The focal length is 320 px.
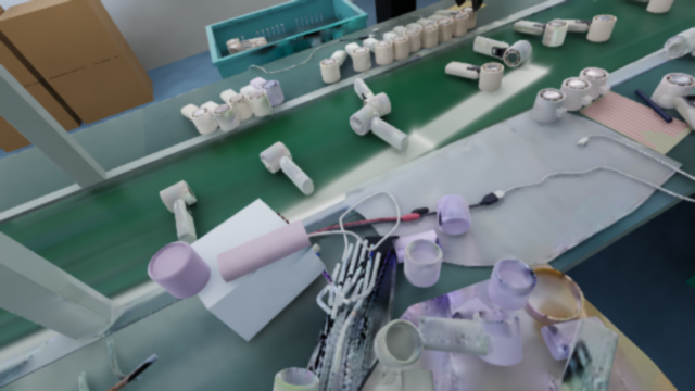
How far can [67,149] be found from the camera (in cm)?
76.3

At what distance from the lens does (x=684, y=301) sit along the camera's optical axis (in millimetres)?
1127

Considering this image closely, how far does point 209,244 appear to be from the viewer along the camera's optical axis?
46.8cm

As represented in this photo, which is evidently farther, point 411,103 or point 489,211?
point 411,103

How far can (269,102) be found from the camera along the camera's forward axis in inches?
36.73

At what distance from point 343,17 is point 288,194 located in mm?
1103

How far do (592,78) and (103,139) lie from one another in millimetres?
1323

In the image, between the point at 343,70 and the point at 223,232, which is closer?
the point at 223,232

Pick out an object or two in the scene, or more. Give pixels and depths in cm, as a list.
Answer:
- cream handheld fan (490,83): 84.1 cm
- grey mat (505,165): 67.0 cm

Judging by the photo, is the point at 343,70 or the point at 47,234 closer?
the point at 47,234

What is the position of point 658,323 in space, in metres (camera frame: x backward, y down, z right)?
(-1.095, 0.430, 1.049)

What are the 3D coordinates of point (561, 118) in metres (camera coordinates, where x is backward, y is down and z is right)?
(-0.738, -0.174, 0.487)

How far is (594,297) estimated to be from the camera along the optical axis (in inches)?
46.52

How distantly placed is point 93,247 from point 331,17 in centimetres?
138.7

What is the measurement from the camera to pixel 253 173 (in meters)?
0.791

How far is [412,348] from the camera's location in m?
0.431

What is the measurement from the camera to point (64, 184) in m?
0.865

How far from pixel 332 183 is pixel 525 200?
0.385m
